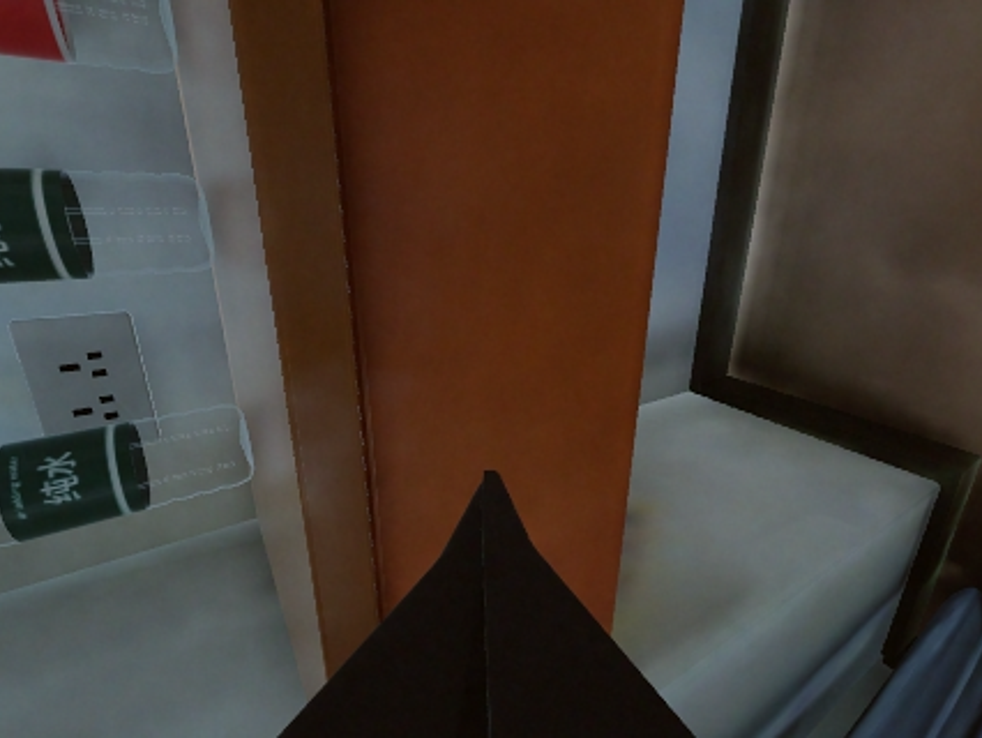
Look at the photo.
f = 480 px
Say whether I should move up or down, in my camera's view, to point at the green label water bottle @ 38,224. Up
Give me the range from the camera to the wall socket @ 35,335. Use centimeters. 36.5 centimetres
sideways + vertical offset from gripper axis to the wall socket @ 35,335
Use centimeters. 34.8 centimetres left, 7.7 centimetres down
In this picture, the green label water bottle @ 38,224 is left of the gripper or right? Left
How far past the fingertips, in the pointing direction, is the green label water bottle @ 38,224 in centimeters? 18.1 centimetres
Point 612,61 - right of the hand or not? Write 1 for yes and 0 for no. 1
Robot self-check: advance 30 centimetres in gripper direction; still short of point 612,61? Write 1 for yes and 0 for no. 0
